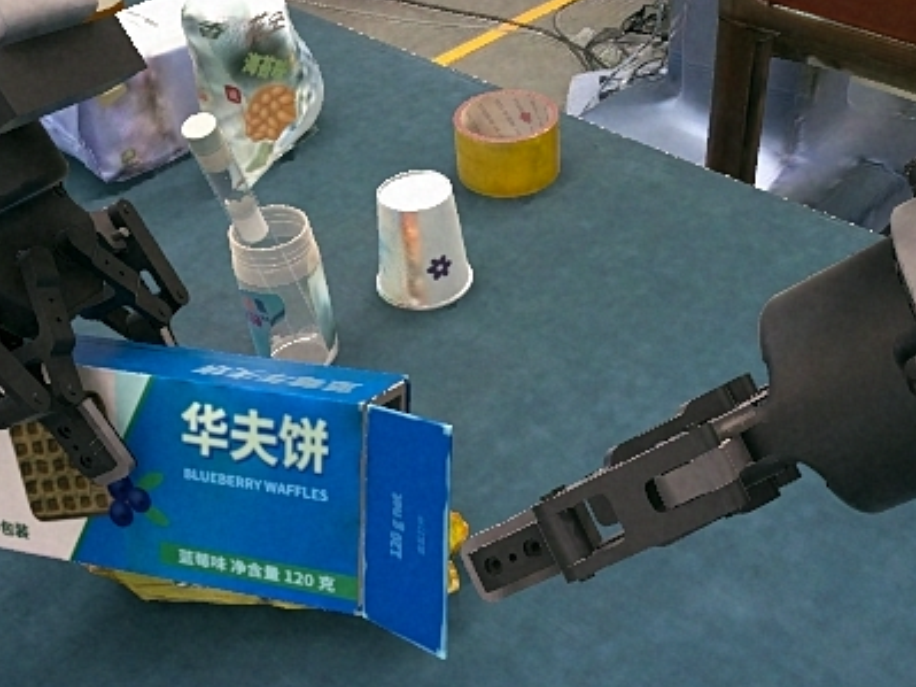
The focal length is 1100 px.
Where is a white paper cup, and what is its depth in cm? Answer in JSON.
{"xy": [425, 203], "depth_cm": 79.5}
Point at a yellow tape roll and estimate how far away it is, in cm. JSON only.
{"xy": [508, 159], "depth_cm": 91.6}
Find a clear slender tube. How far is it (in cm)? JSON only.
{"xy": [216, 164], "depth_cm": 63.8}
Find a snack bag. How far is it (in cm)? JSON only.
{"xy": [272, 81], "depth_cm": 95.6}
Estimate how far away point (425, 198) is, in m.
0.799
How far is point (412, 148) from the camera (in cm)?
100.9
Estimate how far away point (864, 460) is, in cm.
31.0
